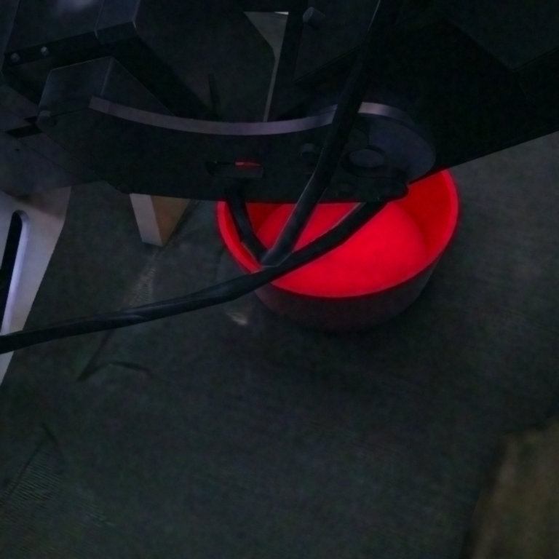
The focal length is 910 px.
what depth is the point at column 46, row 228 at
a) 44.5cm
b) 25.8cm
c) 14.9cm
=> b
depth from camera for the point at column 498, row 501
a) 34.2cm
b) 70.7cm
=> a
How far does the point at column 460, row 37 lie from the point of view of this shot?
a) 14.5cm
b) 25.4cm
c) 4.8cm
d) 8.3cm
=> a
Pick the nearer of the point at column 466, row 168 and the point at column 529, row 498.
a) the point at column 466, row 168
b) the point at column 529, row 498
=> b
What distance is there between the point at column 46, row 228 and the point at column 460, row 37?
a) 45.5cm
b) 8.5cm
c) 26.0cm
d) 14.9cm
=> d
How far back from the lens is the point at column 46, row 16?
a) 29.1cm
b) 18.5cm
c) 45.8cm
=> b
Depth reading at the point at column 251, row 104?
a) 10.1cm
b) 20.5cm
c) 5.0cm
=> b
